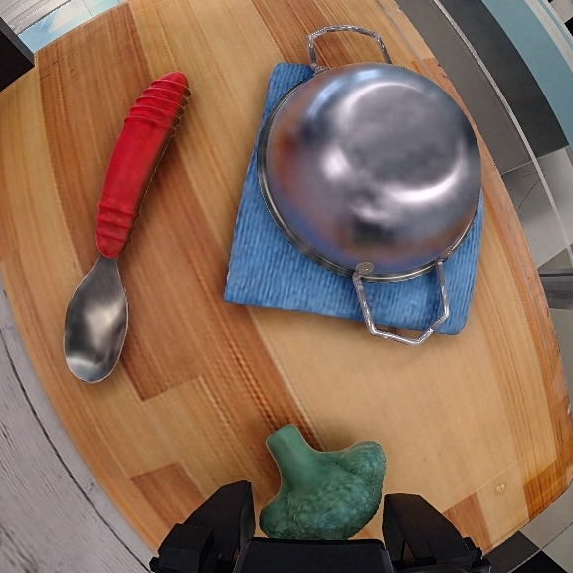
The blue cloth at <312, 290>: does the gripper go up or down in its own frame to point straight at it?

To aim directly at the blue cloth at <312, 290>, the end effector must shift, in its own frame, up.

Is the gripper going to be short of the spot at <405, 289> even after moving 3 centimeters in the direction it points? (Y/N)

N

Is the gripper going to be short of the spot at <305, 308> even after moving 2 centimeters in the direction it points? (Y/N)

N

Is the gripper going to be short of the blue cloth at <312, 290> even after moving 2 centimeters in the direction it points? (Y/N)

N

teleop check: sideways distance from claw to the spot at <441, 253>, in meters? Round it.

Roughly 0.05 meters to the right for the spot at <441, 253>.

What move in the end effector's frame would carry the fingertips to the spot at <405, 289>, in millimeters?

In the end effector's own frame, reaching the spot at <405, 289> takes a move of 35 millimeters to the right, 88 millimeters up and 15 millimeters forward.

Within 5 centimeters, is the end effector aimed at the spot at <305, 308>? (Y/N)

N

